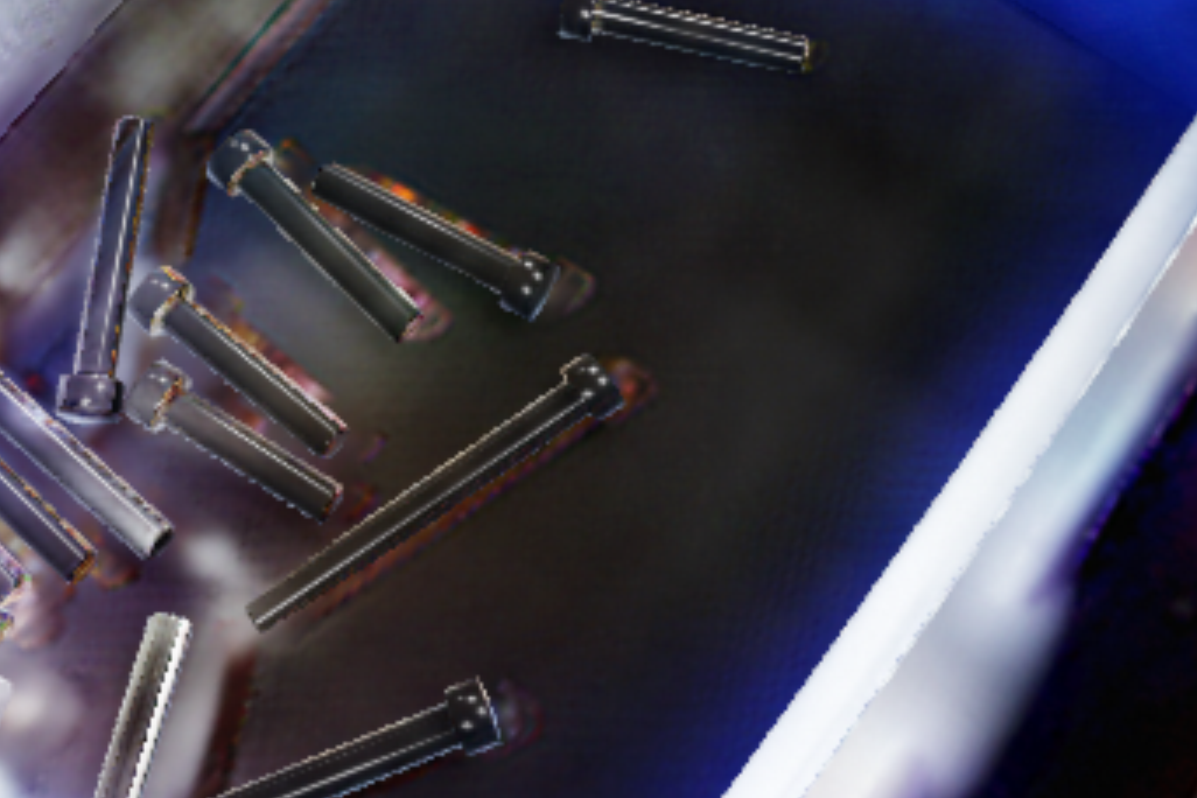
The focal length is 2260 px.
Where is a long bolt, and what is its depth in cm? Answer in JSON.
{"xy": [120, 197], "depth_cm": 39.6}
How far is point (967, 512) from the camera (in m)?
0.314
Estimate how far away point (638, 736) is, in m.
0.363
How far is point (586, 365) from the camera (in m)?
0.382
